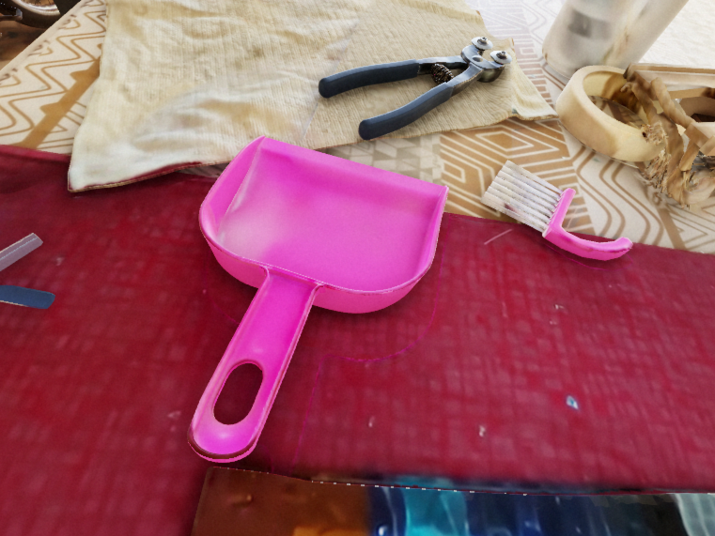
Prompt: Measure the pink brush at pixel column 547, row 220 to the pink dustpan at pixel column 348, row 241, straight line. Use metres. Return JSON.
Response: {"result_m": 0.135}

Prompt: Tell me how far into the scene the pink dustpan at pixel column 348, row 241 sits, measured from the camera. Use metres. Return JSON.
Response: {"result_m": 0.206}

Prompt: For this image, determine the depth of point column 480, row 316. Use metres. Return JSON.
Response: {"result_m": 0.195}

